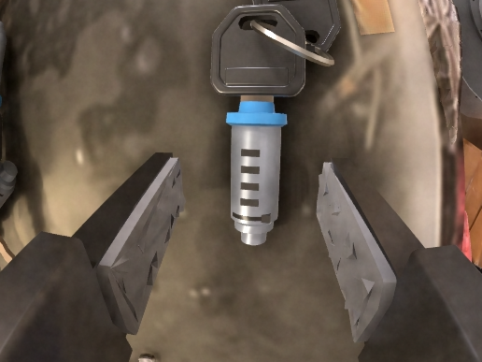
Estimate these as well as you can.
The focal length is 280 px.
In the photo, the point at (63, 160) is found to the left of the gripper.
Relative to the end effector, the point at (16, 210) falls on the left.
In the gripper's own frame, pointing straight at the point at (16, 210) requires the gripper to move down.
